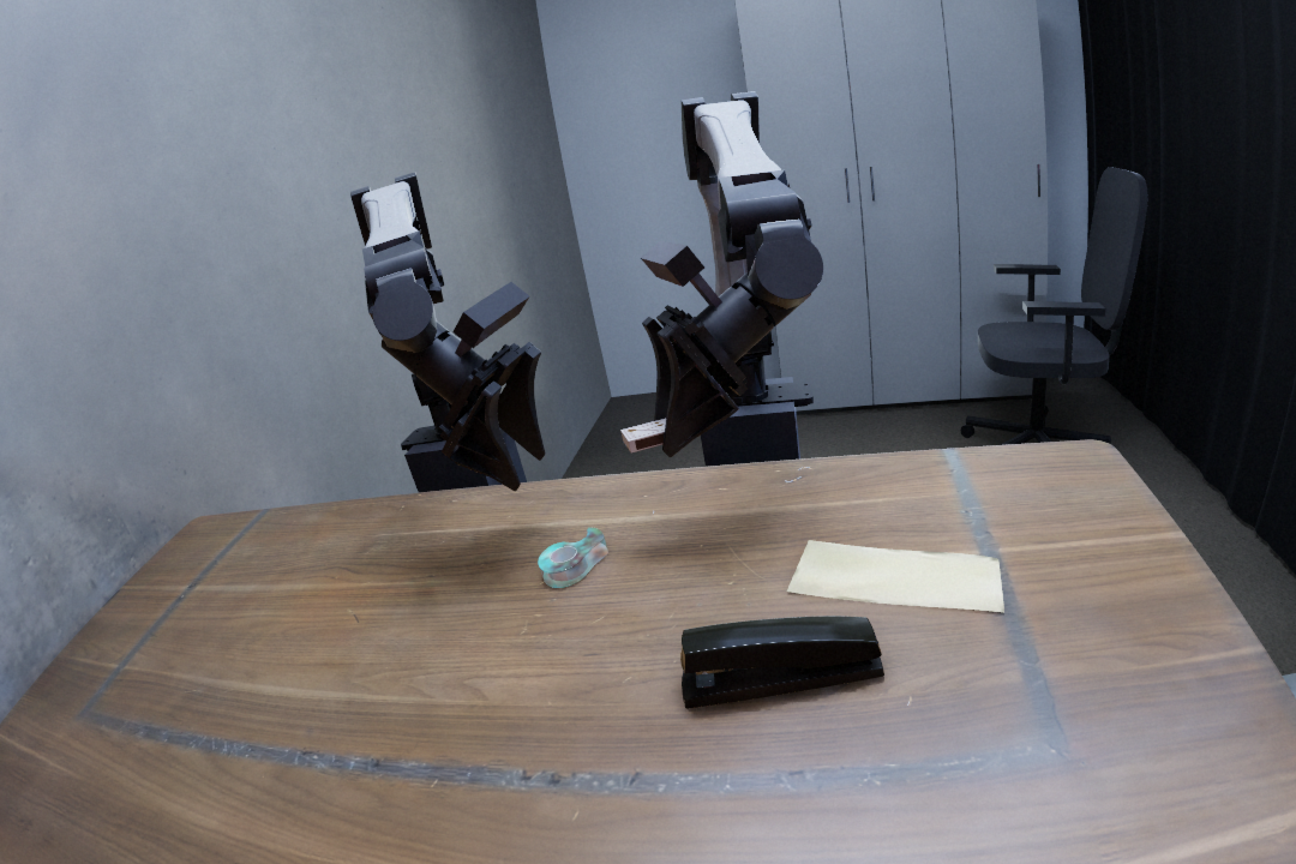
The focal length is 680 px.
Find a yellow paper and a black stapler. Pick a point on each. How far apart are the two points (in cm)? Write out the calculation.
Yellow paper: pixel (946, 579), depth ≈ 58.9 cm
Black stapler: pixel (815, 647), depth ≈ 48.1 cm
Difference in the image plane ≈ 13.7 cm
Depth difference = 58.9 - 48.1 = 10.8 cm
Straight-line distance = √(difference in the image plane² + depth difference²) = √(13.7² + 10.8²) = 17.4 cm
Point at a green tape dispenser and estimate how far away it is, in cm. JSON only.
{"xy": [564, 571], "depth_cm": 64.5}
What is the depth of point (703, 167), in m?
0.768
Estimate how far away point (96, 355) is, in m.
0.723
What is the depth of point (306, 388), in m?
1.285
